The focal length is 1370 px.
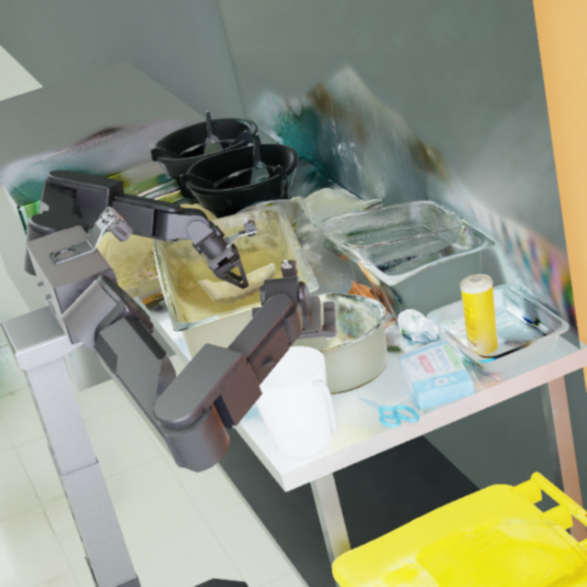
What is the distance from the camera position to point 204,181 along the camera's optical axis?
3629 mm

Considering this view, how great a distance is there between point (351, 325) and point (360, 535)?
0.715 m

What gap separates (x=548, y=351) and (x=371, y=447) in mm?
414

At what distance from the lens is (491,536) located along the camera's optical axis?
2.532 metres

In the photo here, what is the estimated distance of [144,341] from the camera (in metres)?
2.264

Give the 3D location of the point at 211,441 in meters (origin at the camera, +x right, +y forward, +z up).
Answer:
(-0.126, 2.099, -0.227)

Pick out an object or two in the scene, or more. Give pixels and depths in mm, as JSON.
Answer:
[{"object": "blue glove box", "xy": [421, 371], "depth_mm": 2696}, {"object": "rectangular grey container", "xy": [397, 221], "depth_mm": 3132}, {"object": "yellow cylinder", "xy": [473, 316], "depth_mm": 2723}]

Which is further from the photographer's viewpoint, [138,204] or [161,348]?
[138,204]

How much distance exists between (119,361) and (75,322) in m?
0.157

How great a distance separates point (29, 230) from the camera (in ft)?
8.882

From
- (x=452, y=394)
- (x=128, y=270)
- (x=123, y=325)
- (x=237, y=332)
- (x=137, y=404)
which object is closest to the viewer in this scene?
(x=137, y=404)

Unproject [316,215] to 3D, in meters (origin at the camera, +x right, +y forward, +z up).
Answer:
(0.058, 3.414, 0.193)

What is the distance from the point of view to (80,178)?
3.055 meters

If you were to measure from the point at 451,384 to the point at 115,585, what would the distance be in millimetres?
791

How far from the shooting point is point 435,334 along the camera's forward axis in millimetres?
2802

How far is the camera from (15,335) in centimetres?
256.6

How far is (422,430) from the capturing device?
2.631m

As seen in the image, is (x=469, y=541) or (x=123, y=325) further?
(x=469, y=541)
